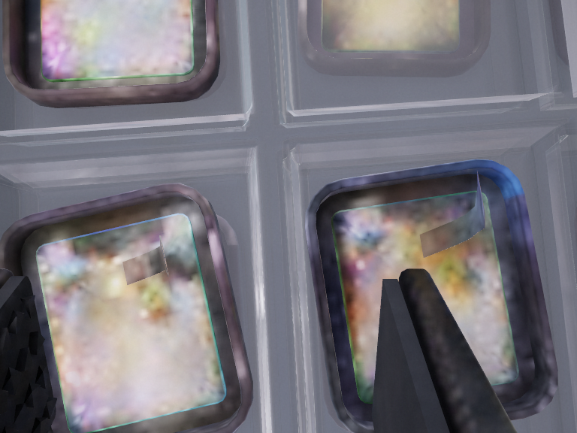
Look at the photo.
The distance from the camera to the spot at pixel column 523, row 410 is 102 mm.
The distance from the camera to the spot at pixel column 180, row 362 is 109 mm.
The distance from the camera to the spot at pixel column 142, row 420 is 108 mm.
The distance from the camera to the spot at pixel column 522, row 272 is 108 mm.
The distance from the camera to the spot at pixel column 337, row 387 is 103 mm.
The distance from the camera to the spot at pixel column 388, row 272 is 110 mm.
